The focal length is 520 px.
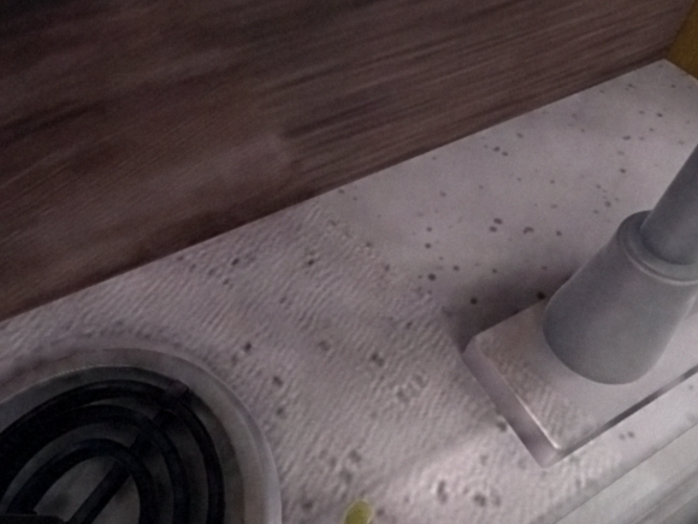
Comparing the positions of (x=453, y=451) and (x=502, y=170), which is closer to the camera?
(x=453, y=451)

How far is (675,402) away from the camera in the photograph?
0.20 metres

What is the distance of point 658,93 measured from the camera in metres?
0.32

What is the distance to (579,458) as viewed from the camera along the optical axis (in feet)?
0.63

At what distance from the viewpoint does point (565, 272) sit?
0.24m

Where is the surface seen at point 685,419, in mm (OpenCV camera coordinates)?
(130, 61, 201)

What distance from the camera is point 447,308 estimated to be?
0.23m

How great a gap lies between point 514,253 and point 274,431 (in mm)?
137

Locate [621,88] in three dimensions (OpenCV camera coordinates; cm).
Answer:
(16.9, -10.7, 32.3)

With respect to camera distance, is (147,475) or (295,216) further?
(295,216)

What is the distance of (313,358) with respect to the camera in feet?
0.71

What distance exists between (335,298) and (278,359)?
0.04m

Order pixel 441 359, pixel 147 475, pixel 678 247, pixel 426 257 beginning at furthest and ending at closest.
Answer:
pixel 426 257 > pixel 441 359 > pixel 147 475 > pixel 678 247

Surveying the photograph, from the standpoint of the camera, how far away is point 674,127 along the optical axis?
302 millimetres

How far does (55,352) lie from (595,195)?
0.873 ft

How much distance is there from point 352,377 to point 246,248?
0.274 feet

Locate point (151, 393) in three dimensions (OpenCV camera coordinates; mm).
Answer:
(-72, 48, 190)

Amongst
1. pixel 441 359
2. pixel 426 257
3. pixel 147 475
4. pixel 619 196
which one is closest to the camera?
pixel 147 475

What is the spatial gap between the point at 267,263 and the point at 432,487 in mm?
121

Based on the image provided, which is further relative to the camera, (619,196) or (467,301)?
(619,196)

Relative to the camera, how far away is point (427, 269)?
0.799 feet

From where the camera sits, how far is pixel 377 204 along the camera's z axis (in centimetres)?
26.8

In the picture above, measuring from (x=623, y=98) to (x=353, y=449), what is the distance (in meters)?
0.27
